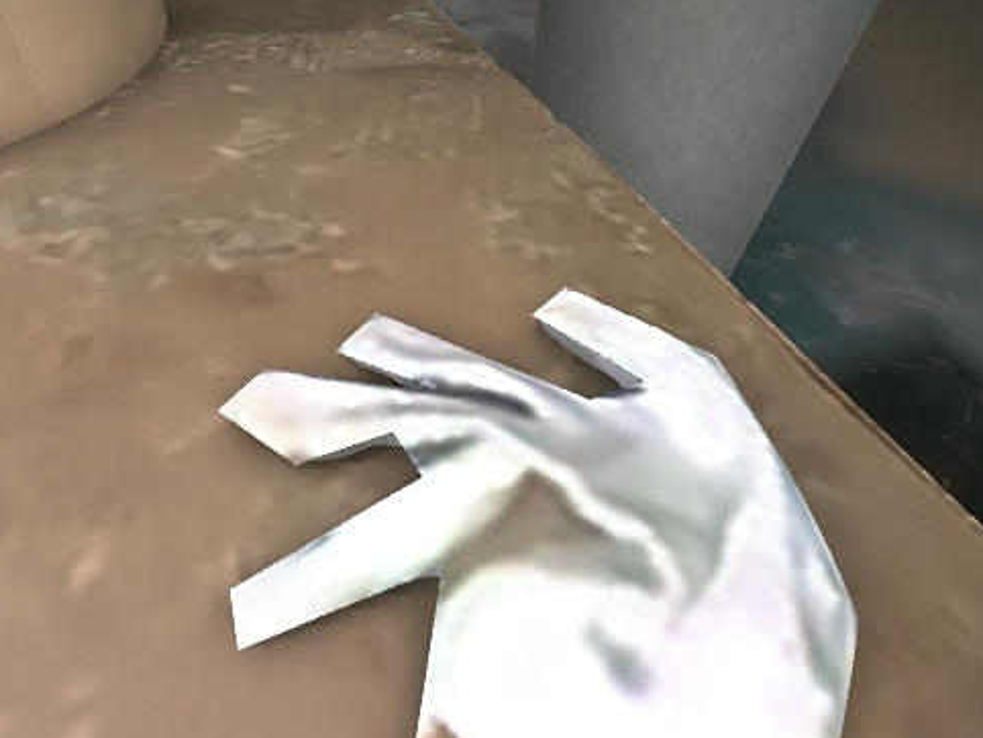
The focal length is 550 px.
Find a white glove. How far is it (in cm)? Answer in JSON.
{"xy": [686, 657], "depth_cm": 7.7}
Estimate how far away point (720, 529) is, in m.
0.088
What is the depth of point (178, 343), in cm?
12.2
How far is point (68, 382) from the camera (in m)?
0.113
